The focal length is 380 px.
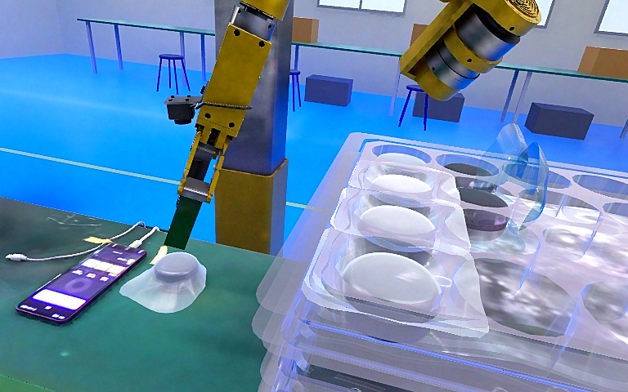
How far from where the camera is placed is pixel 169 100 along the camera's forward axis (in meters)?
0.373

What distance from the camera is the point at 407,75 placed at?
0.524 meters

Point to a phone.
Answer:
(104, 267)

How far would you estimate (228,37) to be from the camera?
0.329 m

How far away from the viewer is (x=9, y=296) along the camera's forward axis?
47.4 cm

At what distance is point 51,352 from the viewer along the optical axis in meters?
0.406

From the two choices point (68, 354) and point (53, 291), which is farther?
point (53, 291)

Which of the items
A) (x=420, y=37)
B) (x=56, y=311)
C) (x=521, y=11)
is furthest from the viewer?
(x=420, y=37)

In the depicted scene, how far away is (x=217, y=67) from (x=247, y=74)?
2.6 cm

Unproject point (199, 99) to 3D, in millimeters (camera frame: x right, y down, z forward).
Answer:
(-116, -98, 384)

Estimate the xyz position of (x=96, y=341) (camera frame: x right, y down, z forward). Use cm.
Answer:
(-24.1, 16.2, 42.3)

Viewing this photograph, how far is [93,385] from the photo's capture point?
1.232 ft

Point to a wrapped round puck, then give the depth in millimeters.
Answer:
[164,291], 483 millimeters

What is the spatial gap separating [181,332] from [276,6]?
1.204 feet

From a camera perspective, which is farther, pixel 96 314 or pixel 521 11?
pixel 96 314

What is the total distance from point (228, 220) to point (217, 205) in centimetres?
5.1

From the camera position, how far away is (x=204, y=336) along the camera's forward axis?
44.3cm

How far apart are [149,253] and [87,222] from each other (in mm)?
152

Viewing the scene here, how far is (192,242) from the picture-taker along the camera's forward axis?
61.6 centimetres
